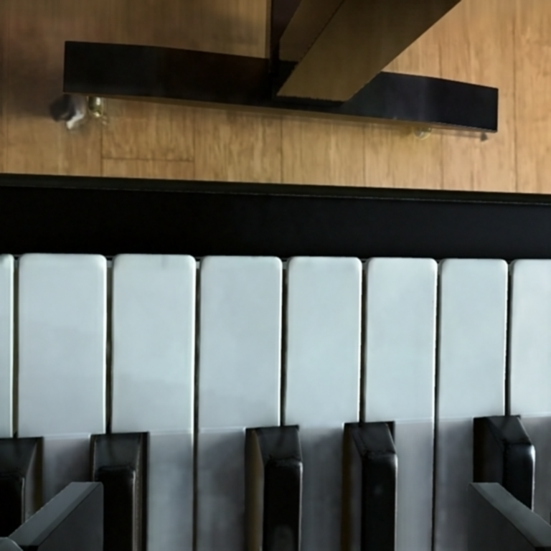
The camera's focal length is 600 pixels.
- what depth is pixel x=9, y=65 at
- Approximately 0.865 metres.
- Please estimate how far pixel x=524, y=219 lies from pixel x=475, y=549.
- Approximately 0.116 metres.
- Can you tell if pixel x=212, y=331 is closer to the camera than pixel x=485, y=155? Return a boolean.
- True
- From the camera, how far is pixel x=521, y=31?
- Approximately 1.034 metres.
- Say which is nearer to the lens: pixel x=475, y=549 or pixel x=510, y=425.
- Pixel x=475, y=549.
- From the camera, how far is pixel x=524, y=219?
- Approximately 0.206 metres.
